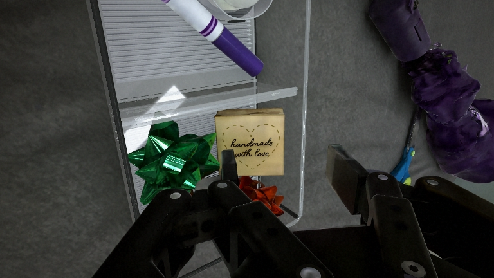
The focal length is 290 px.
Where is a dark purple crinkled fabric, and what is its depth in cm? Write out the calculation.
Location: (449, 93)
Endpoints: (412, 100), (468, 74)
Span in the image = √((468 − 412)² + (100 − 74)²) = 62 px
True span ≈ 7.1 cm
Depth = focal length × true span ÷ span in the image = 290 × 7.1 ÷ 62 = 33.2 cm
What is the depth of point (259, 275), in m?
0.078
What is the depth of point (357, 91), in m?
0.333
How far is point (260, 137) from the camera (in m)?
0.220
